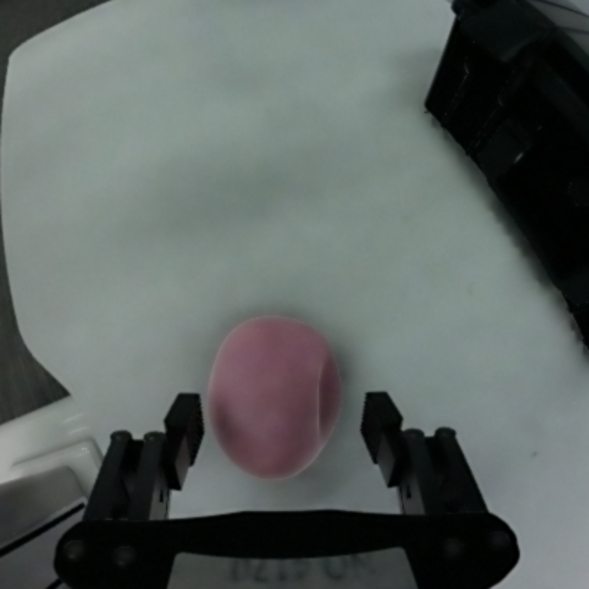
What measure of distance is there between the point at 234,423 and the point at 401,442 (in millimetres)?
58

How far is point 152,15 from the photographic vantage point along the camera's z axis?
233 mm

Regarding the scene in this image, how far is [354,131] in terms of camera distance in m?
0.206

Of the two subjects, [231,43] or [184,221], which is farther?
[231,43]

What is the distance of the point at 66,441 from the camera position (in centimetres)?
48.9

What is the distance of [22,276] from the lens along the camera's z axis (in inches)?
6.14

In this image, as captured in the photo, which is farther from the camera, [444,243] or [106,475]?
[444,243]

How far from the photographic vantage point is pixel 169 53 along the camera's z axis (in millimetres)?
215

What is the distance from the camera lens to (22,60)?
0.675ft

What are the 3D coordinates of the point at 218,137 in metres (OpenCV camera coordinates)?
(-0.050, -0.103, 0.194)

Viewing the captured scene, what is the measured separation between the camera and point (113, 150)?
18.4 cm

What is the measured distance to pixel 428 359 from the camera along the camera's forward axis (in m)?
0.171

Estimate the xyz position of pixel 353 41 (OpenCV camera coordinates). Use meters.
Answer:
(0.060, -0.236, 0.240)

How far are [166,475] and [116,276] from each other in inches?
4.84

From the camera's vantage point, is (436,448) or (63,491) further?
(63,491)

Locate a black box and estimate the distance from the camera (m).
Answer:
[588, 168], 0.120 m

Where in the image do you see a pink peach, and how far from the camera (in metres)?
(287,416), 0.111 metres

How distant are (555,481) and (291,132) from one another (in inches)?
12.43

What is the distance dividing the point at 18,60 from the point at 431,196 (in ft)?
1.497
